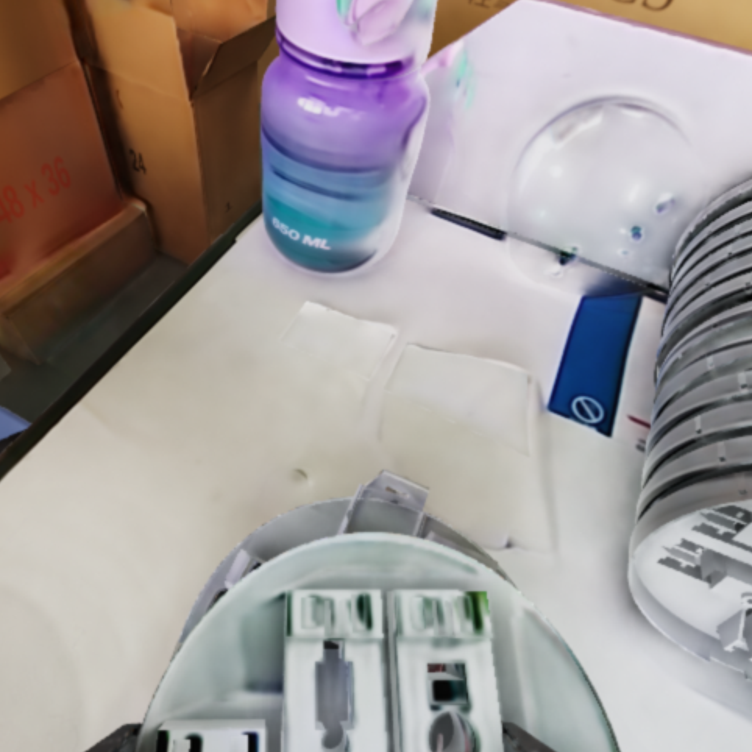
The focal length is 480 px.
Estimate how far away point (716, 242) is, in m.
0.243
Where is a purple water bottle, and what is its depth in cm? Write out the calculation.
Position in the image: (359, 163)
Opposite edges: (324, 272), (347, 79)
Size in the image = √((347 − 324)² + (272 − 79)²) = 194 px
Real size ≈ 10.6 cm
Depth = focal length × real size / size in the image = 480 × 10.6 / 194 = 26.2 cm
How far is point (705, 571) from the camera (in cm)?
18.3
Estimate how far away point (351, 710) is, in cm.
10.0
